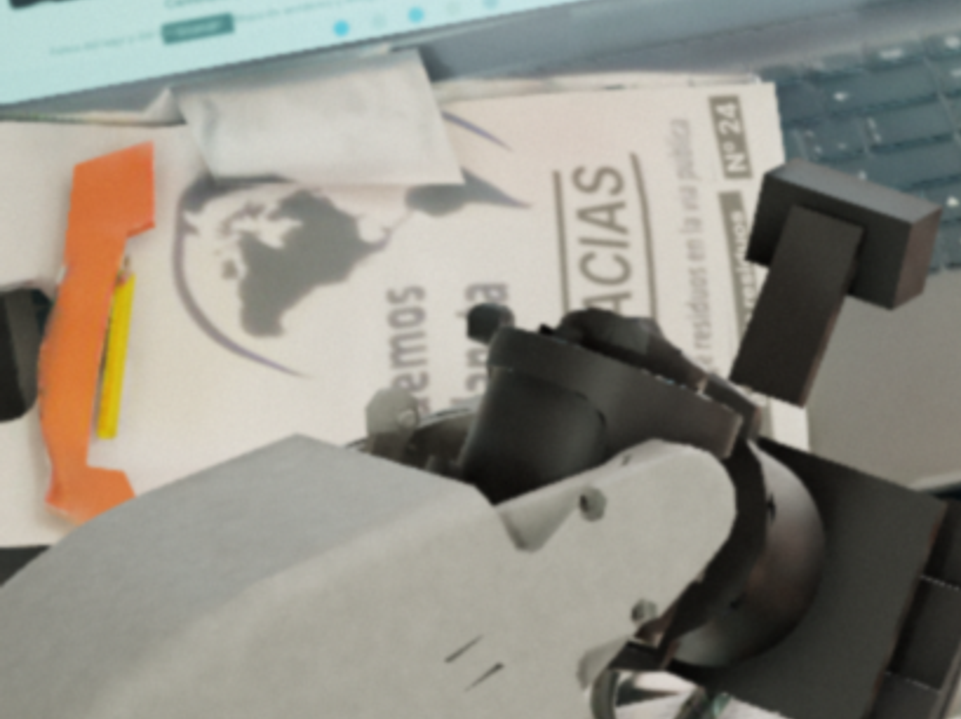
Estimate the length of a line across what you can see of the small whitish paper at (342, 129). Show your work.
True size ≈ 7.5 cm
Edge pixels: (202, 152), (441, 114)
Size in the image = √((441 - 202)² + (152 - 114)²) = 242 px
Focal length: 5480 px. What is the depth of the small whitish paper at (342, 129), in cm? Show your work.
Depth = focal length · true size / size in the image = 5480 · 7.5 / 242 = 169.8 cm
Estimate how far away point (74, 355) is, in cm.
163.7
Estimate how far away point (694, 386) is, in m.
1.286
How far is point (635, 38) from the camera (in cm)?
174.4
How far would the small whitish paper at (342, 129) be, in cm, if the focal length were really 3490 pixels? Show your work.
Depth = focal length · true size / size in the image = 3490 · 7.5 / 242 = 108.2 cm
